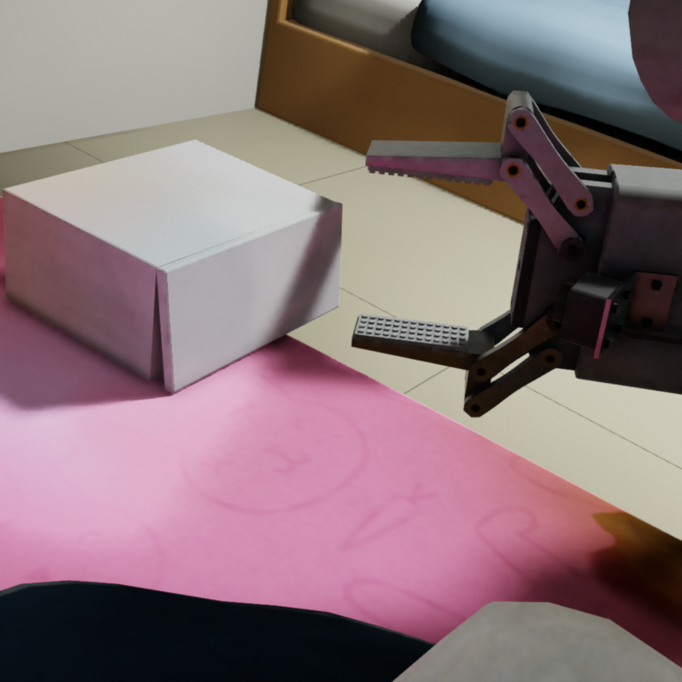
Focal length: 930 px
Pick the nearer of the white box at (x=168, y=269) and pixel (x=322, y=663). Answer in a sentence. Comparing the white box at (x=168, y=269) with pixel (x=322, y=663), the nearer to the camera is pixel (x=322, y=663).
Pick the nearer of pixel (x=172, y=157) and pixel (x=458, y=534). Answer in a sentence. Comparing pixel (x=172, y=157) with pixel (x=458, y=534), the nearer to the camera is pixel (x=458, y=534).
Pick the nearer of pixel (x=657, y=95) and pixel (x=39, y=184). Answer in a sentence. Comparing pixel (x=657, y=95) with pixel (x=39, y=184), the nearer to the camera is pixel (x=657, y=95).
